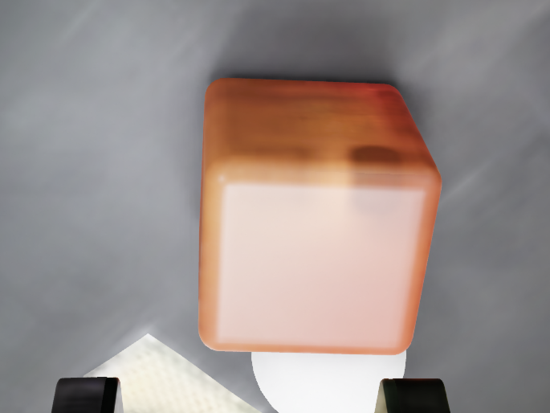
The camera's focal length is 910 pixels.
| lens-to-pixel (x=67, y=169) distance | 230 millimetres |
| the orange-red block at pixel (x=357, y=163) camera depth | 180 millimetres |
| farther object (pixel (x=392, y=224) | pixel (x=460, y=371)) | Pixel (x=460, y=371) |
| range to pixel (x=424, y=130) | 230 millimetres |
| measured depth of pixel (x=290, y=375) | 222 millimetres |
